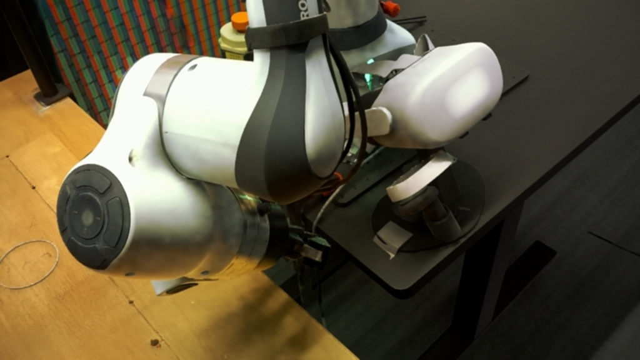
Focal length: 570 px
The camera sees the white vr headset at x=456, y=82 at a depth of 649 millimetres.
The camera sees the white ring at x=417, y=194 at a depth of 708 millimetres.
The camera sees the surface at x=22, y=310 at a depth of 703 millimetres.
